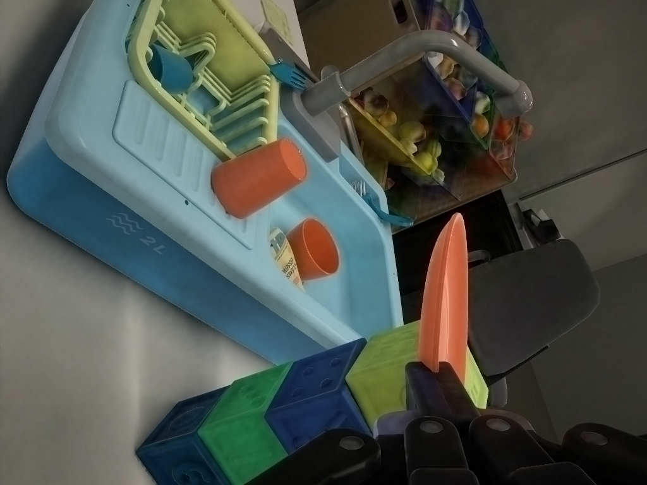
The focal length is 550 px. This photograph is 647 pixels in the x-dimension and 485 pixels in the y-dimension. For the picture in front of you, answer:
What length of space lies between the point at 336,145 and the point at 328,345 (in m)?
0.212

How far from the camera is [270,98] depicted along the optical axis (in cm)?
48.3

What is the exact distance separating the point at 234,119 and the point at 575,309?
5.232 feet

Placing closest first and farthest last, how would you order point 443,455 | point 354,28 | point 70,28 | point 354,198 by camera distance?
point 443,455 < point 70,28 < point 354,198 < point 354,28

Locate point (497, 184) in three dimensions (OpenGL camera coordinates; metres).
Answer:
(0.616, 0.204, -1.962)

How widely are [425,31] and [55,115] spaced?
0.317m

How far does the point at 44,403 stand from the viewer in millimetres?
318

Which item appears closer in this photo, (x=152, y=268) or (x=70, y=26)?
(x=152, y=268)

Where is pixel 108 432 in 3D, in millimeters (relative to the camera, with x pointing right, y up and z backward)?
(-134, -118, -346)

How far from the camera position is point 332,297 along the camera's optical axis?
0.585 m

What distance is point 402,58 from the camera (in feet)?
1.594

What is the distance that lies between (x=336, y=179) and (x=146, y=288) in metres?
0.228

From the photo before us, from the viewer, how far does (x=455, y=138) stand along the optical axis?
1.685 meters

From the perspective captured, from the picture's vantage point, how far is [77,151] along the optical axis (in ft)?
0.931

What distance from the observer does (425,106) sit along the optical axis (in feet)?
4.962

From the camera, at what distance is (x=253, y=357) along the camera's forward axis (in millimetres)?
498

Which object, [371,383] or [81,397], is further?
[81,397]

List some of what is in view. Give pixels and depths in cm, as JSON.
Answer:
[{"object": "yellow sticky note", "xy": [275, 12], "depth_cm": 86.5}, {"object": "orange plate", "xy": [452, 306], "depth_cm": 23.7}, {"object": "light yellow green drying rack", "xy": [231, 60], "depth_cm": 49.2}, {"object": "orange cup", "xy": [272, 171], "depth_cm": 34.8}]
